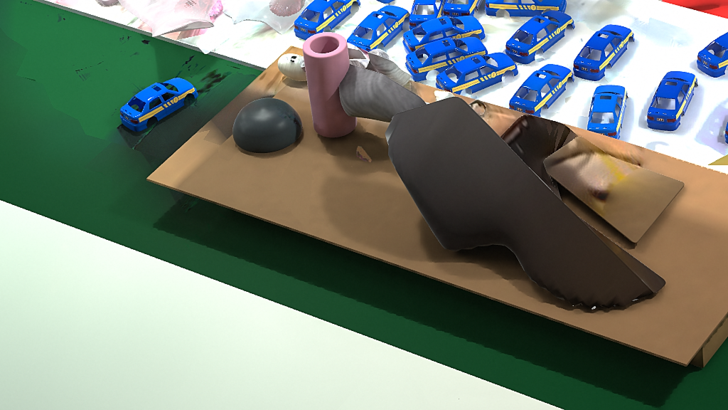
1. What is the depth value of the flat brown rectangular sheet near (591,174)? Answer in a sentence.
From the viewpoint of this photo, the flat brown rectangular sheet near (591,174) is 3.49 m away.
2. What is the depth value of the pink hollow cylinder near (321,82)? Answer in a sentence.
From the viewpoint of this photo, the pink hollow cylinder near (321,82) is 3.61 m away.
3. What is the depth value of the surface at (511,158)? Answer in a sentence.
From the viewpoint of this photo, the surface at (511,158) is 3.40 m away.
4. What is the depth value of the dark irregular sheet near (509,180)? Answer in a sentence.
From the viewpoint of this photo, the dark irregular sheet near (509,180) is 3.39 m away.
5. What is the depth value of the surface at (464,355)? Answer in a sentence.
From the viewpoint of this photo, the surface at (464,355) is 3.35 m away.
